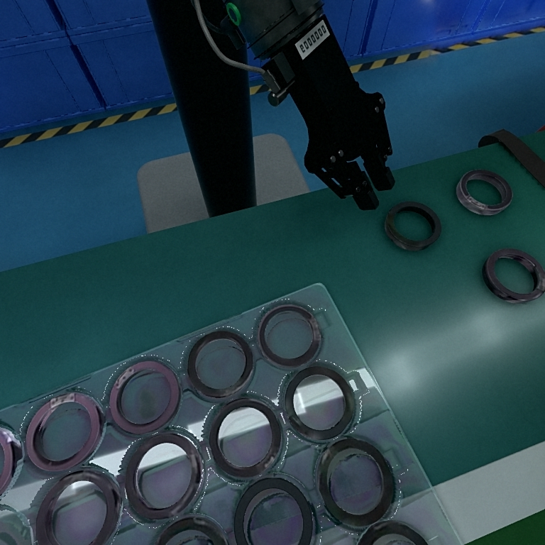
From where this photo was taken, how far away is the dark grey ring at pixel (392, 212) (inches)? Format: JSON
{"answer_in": 14.1}
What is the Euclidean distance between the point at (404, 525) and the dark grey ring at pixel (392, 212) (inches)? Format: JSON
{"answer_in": 10.8}
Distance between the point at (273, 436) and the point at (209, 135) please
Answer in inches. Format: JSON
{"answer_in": 19.6}
